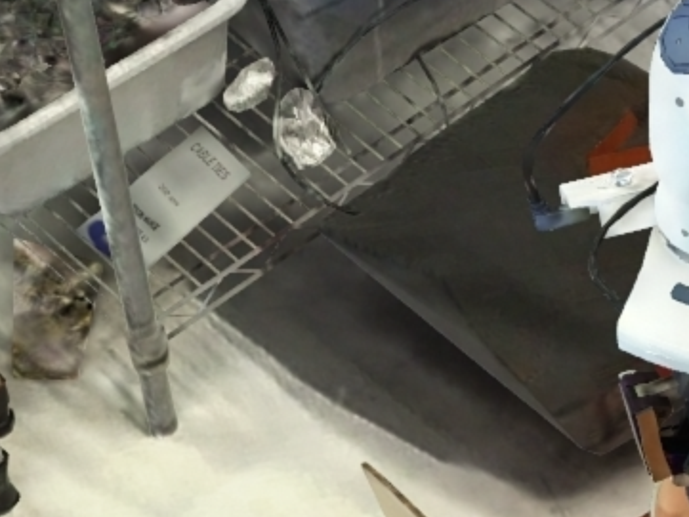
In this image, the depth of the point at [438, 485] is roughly 10.9 ft.
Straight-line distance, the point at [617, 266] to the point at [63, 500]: 1.7 ft.
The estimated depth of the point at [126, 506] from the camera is 11.0 ft.
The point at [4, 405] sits 11.0 ft from the camera.
